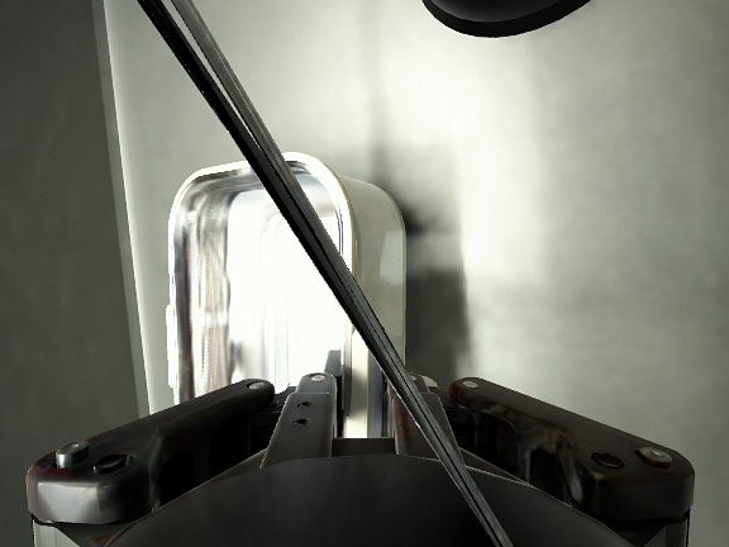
Prompt: Need to know the nearer one: the surface at (543, 199) or the surface at (115, 70).
Response: the surface at (543, 199)

Prompt: Of the two, the surface at (6, 317) and the surface at (546, 332), which one is farther back?
Response: the surface at (6, 317)

Prompt: Okay, the surface at (57, 48) versus the surface at (349, 138): which one's closer to the camera?
Response: the surface at (349, 138)

Prompt: Check whether the distance from the camera to the surface at (570, 103) is below 11 centimeters.
Response: no

Prompt: The surface at (6, 317) and the surface at (57, 48): distance? A rough figure will do.
Response: 20 centimeters

